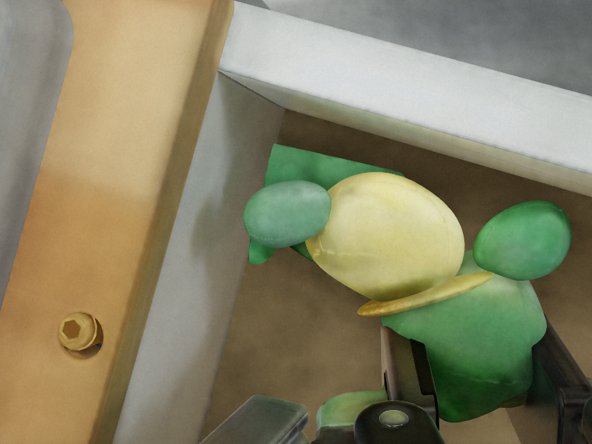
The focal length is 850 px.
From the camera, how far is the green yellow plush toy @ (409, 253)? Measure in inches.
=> 5.8
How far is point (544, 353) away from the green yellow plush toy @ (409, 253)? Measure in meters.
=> 0.029
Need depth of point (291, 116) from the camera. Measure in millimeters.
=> 206
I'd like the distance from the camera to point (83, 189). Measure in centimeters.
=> 13.8
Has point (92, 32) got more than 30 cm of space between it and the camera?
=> no
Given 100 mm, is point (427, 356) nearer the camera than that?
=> no
